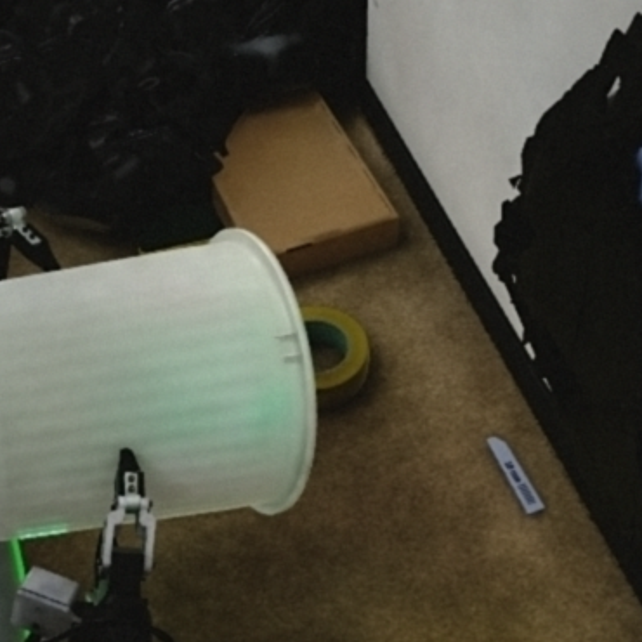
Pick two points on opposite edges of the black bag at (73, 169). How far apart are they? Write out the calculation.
True size ≈ 15.6 cm
Edge pixels: (56, 221), (93, 111)
Size in the image = √((93 − 56)² + (221 − 111)²) = 116 px
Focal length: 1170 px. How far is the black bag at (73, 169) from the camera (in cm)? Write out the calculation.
Depth = focal length × true size / size in the image = 1170 × 15.6 / 116 = 157.3 cm
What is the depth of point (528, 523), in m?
1.260
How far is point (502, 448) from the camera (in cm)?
131.3
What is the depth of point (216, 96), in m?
1.571
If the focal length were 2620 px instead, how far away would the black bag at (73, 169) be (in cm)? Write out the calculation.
Depth = focal length × true size / size in the image = 2620 × 15.6 / 116 = 352.3 cm
